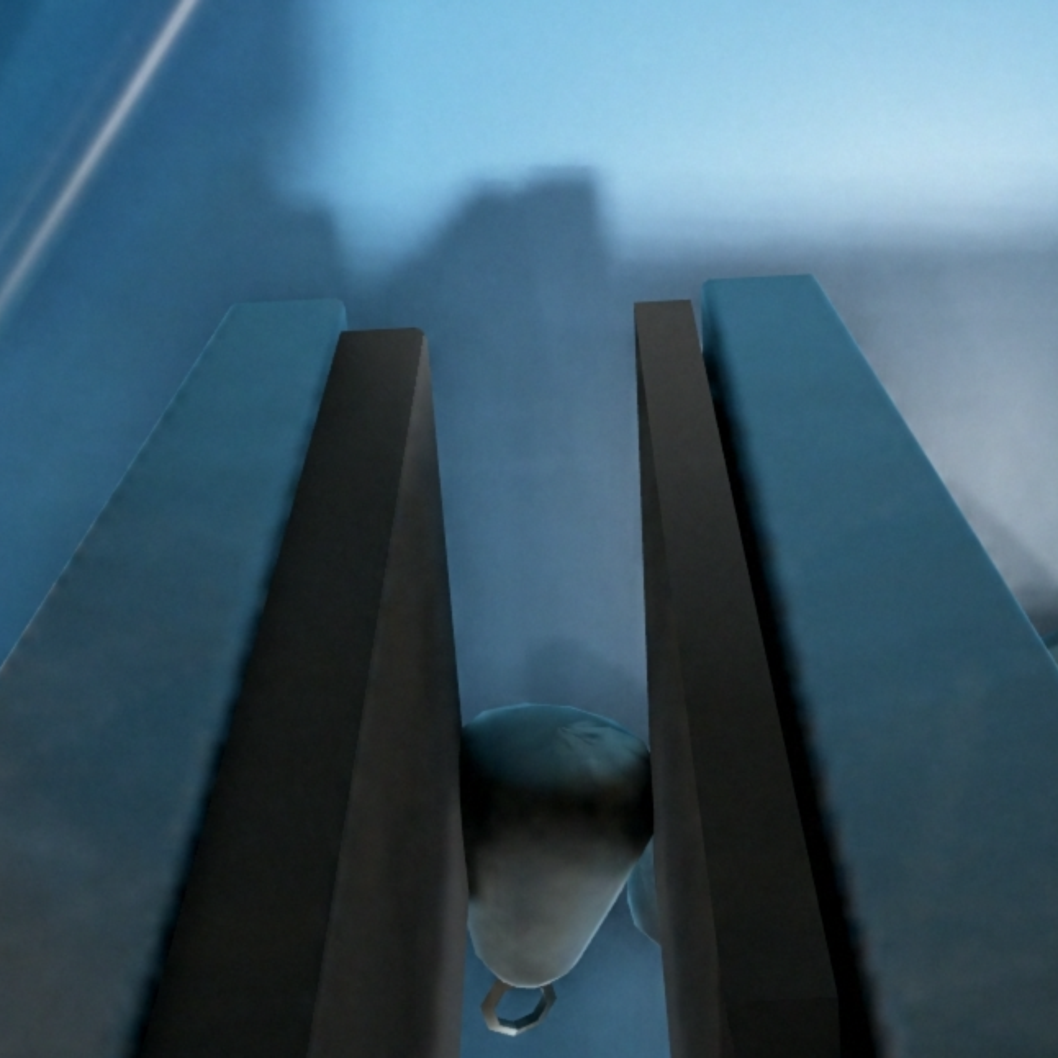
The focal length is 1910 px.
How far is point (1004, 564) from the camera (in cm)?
10.9
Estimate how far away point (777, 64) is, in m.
0.104
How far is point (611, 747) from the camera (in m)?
0.074
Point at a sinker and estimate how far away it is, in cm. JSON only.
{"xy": [559, 795], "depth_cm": 7.2}
